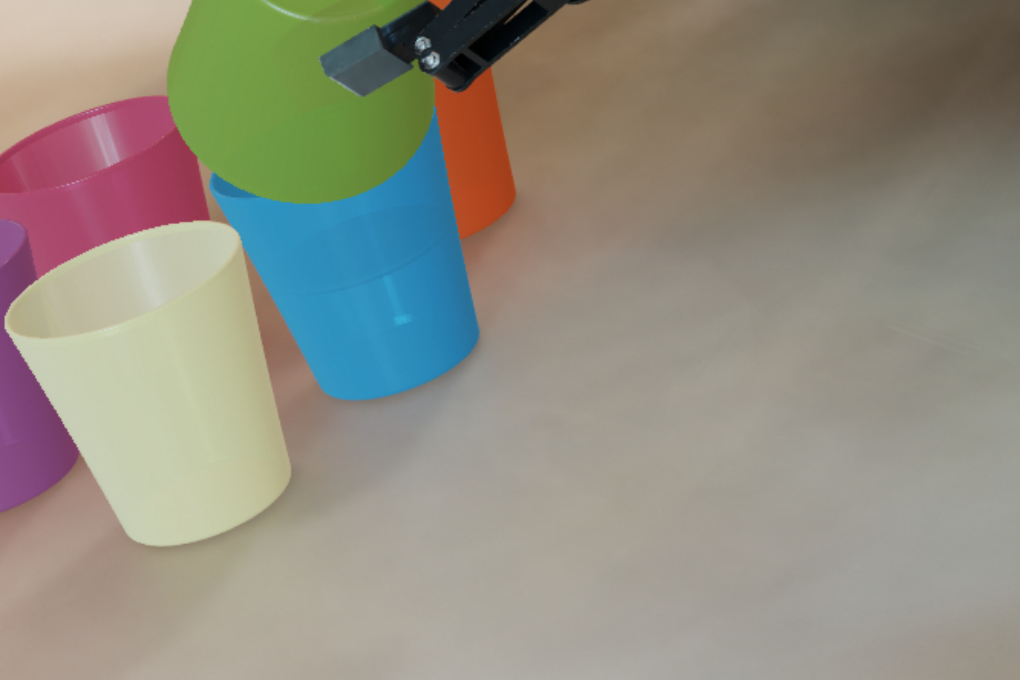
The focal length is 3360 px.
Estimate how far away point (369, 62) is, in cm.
89.4
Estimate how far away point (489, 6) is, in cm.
87.7
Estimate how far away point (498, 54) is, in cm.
89.0
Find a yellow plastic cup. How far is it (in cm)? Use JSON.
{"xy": [153, 425], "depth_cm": 102.1}
